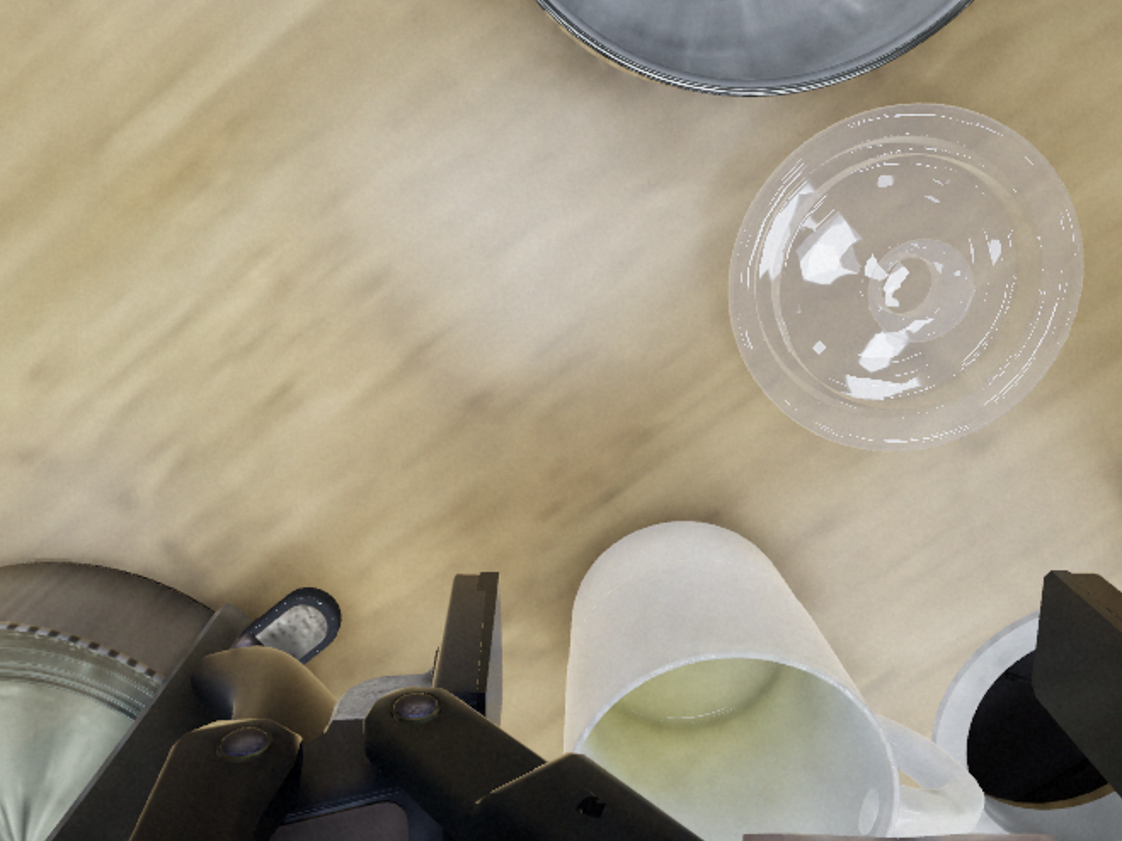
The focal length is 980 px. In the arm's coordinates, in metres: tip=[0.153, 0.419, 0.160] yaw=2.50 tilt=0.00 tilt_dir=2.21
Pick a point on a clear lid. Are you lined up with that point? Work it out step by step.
Clear lid: at (967, 242)
Going straight down, the gripper lands at: (672, 419)
Offset right in the image ~ 0.074 m
Offset up in the image ~ 0.049 m
Image right, in the arm's axes = (cos(yaw), sin(yaw)) = (cos(2.50), sin(2.50)) = (-0.801, 0.598)
Image up, in the arm's axes = (-sin(yaw), cos(yaw)) = (-0.598, -0.801)
Move = offset right * image right + offset up * image up = 0.074 * (-0.801, 0.598) + 0.049 * (-0.598, -0.801) = (-0.089, 0.005) m
Goal = tip + move = (0.153, 0.419) + (-0.089, 0.005) = (0.064, 0.424) m
Length of the move = sqrt((-0.089)**2 + 0.005**2) = 0.089 m
Lined up (within 0.02 m)? 0.089 >= 0.02, so no
